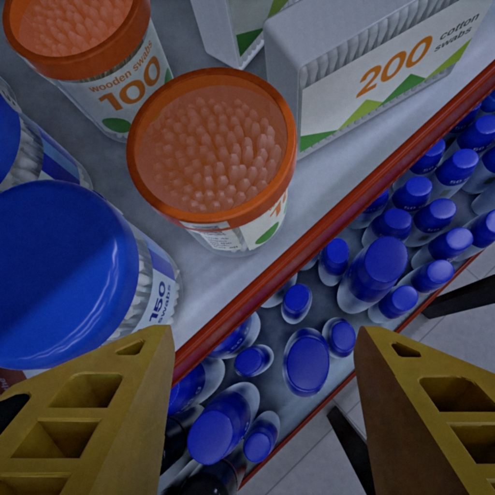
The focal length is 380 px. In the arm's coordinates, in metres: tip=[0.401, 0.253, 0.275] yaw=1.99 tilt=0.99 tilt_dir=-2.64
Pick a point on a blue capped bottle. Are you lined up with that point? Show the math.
Blue capped bottle: at (218, 429)
Going straight down, the gripper lands at: (285, 349)
Offset right in the image ≈ -0.057 m
Offset up in the image ≈ -0.066 m
Image right, in the arm's axes = (cos(yaw), sin(yaw)) = (cos(1.99), sin(1.99)) = (-0.407, 0.913)
Image up, in the arm's axes = (-sin(yaw), cos(yaw)) = (-0.913, -0.407)
Move = offset right × image right + offset up × image up = -0.057 × (-0.407, 0.913) + (-0.066) × (-0.913, -0.407) = (0.083, -0.025) m
New position = tip + move = (0.401, 0.253) + (0.083, -0.025) = (0.484, 0.228) m
Length of the move = √(0.083² + (-0.025)²) = 0.087 m
Lined up (within 0.02 m)? 0.087 ≥ 0.02, so no
